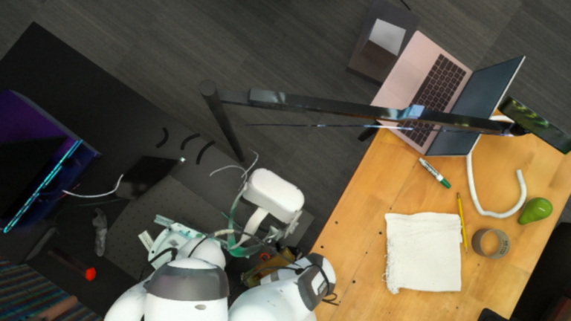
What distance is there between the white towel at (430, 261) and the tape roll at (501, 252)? approx. 0.204 m
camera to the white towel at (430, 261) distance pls approx. 1.168 m
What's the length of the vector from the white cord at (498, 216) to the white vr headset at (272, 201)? approx. 0.673 m
